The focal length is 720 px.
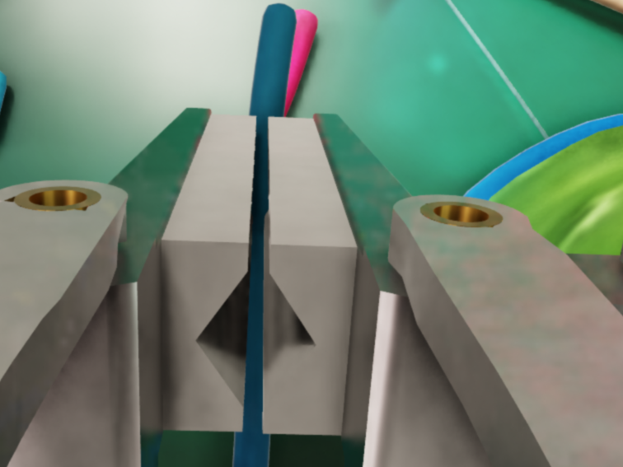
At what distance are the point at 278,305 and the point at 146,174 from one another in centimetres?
2.1

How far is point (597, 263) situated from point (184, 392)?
1.49 inches

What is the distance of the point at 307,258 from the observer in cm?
6.3

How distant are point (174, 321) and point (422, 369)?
24mm

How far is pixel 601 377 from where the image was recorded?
0.104 feet

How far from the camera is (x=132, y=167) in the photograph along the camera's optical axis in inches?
3.18

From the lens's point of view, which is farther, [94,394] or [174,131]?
[174,131]

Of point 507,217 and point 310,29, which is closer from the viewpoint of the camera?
point 507,217

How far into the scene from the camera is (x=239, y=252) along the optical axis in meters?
0.063

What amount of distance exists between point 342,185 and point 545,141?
11.0cm

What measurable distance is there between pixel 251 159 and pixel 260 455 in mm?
55

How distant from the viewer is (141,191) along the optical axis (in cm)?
7.2

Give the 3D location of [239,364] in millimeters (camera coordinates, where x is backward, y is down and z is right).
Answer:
(-74, 13, -7)

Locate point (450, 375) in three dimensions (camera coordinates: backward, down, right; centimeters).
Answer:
(-3.8, 0.8, 0.7)

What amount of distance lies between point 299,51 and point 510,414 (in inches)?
5.97

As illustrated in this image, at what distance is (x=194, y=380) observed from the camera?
0.219ft

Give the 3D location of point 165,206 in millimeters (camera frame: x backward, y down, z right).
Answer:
(-68, -3, -14)

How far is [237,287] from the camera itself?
8.9cm

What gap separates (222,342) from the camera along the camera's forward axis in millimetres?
72

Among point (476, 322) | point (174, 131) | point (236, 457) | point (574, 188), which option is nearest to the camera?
point (476, 322)

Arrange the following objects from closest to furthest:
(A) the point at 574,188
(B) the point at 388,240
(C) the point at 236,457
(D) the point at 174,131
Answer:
(B) the point at 388,240 → (D) the point at 174,131 → (C) the point at 236,457 → (A) the point at 574,188

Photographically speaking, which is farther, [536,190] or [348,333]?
[536,190]

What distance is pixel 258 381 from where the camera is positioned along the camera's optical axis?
0.121m
